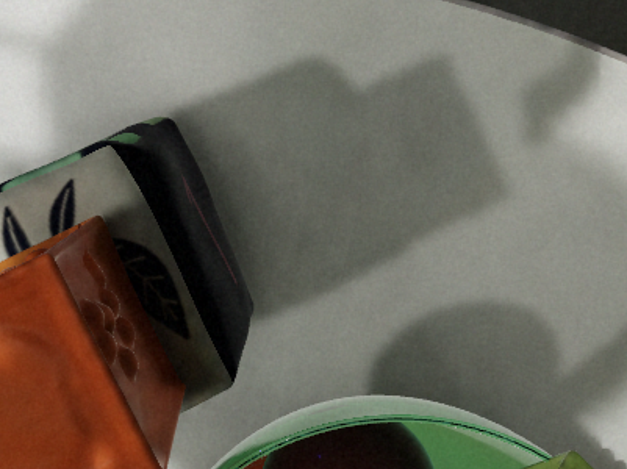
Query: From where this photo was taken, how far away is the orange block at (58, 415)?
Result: The orange block at (58, 415) sits about 0.165 metres away.
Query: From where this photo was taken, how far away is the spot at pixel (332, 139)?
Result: The spot at pixel (332, 139) sits about 0.293 metres away.
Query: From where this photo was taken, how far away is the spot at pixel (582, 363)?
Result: The spot at pixel (582, 363) sits about 0.314 metres away.
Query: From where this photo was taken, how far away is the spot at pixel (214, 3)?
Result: The spot at pixel (214, 3) sits about 0.281 metres away.
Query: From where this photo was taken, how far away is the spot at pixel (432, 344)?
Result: The spot at pixel (432, 344) sits about 0.309 metres away.
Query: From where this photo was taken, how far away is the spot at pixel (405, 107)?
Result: The spot at pixel (405, 107) sits about 0.293 metres away.
